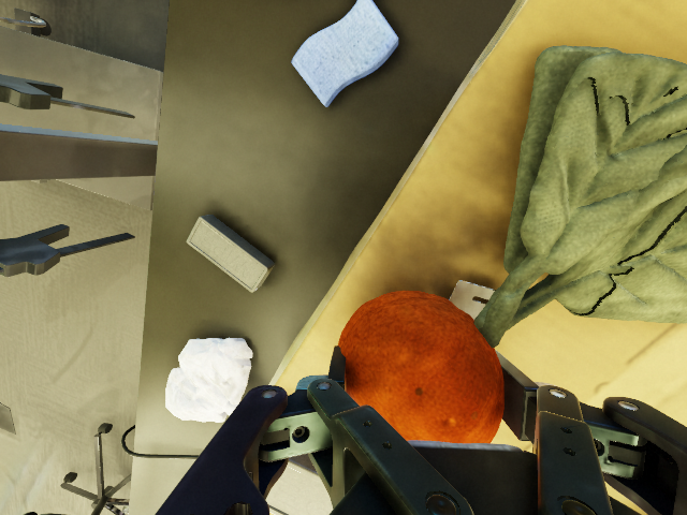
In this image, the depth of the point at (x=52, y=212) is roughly 1428 millimeters.
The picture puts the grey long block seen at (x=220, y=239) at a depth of 447 millimeters.
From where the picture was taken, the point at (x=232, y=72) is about 407 millimeters away.
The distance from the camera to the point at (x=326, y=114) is 400 millimeters.
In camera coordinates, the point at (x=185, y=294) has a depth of 522 millimeters.
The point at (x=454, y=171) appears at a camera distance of 152 millimeters.
